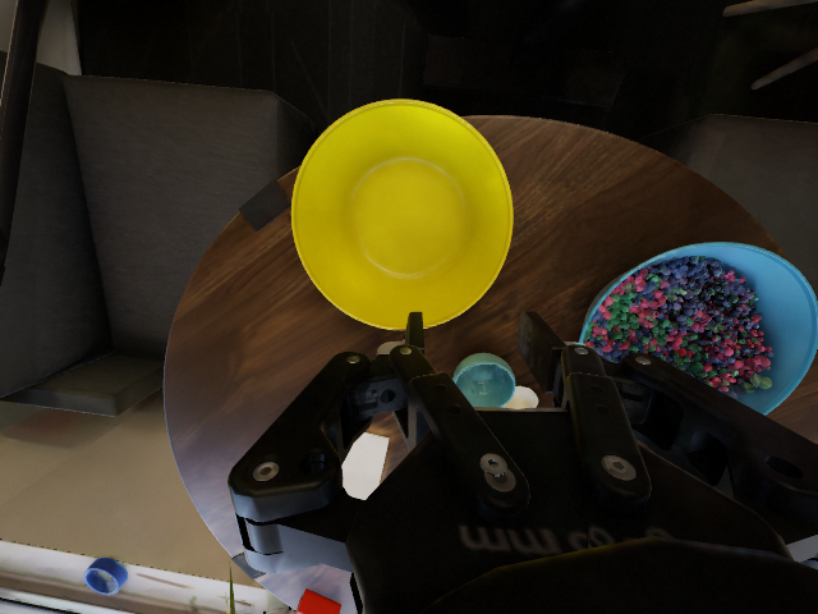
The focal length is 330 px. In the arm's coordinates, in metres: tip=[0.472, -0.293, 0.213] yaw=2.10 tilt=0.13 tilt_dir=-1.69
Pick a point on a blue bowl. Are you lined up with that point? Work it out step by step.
Blue bowl: pixel (794, 334)
Where the gripper would land: (458, 270)
Error right in the image ≈ 0.264 m
Error up in the image ≈ -0.040 m
Image right, in the arm's axes = (cos(yaw), sin(yaw)) = (cos(2.10), sin(2.10)) = (-0.505, 0.863)
Image up, in the arm's axes = (-sin(yaw), cos(yaw)) = (-0.863, -0.505)
Move = error right × image right + error up × image up = 0.264 × (-0.505, 0.863) + (-0.040) × (-0.863, -0.505) = (-0.099, 0.248) m
New position = tip + move = (0.472, -0.293) + (-0.099, 0.248) = (0.373, -0.045) m
Length of the move = √((-0.099)² + 0.248²) = 0.267 m
Lined up (within 0.02 m)? 0.267 ≥ 0.02, so no
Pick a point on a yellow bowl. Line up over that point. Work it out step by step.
Yellow bowl: pixel (387, 241)
Where the gripper would land: (458, 270)
Error right in the image ≈ -0.069 m
Error up in the image ≈ 0.024 m
Image right, in the arm's axes = (cos(yaw), sin(yaw)) = (cos(2.10), sin(2.10)) = (-0.505, 0.863)
Image up, in the arm's axes = (-sin(yaw), cos(yaw)) = (-0.863, -0.505)
Move = error right × image right + error up × image up = -0.069 × (-0.505, 0.863) + 0.024 × (-0.863, -0.505) = (0.014, -0.072) m
New position = tip + move = (0.472, -0.293) + (0.014, -0.072) = (0.486, -0.365) m
Length of the move = √(0.014² + (-0.072)²) = 0.073 m
Lined up to begin with (within 0.02 m)? 0.073 ≥ 0.02, so no
